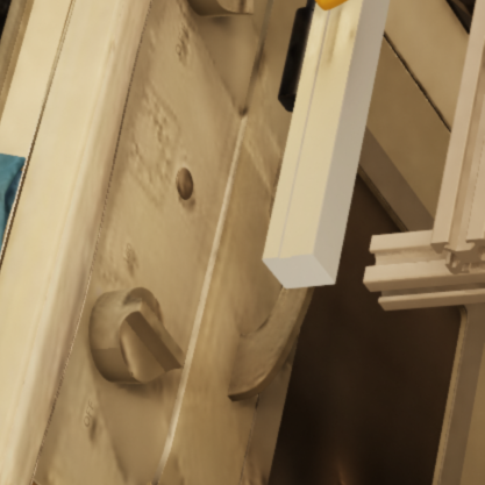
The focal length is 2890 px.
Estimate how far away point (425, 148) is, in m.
1.422
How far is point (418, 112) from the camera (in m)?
1.418
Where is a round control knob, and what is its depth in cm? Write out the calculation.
Position in the image: (144, 349)
Edges: (106, 292), (151, 381)
Size in the image = sqrt((151 - 106)**2 + (381 - 292)**2) = 100 px
Actual size ~ 4.0 cm
Distance from the camera = focal length * actual size / size in the image = 2890 * 4.0 / 100 = 115.6 cm
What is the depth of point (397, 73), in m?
1.401
